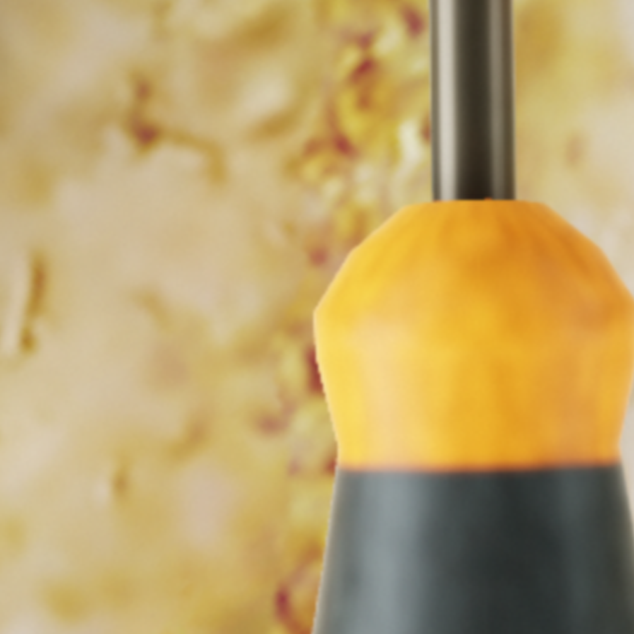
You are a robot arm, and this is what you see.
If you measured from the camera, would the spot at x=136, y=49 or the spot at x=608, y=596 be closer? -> the spot at x=608, y=596
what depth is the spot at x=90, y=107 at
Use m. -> about 0.182 m
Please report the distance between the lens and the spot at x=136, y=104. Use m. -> about 0.181 m
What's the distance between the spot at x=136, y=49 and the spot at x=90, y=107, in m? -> about 0.008 m
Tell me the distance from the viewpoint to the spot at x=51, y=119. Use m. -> about 0.182 m
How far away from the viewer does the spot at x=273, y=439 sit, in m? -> about 0.180 m
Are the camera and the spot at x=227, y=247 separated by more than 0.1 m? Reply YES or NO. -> YES
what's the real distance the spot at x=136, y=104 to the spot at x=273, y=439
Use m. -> about 0.038 m
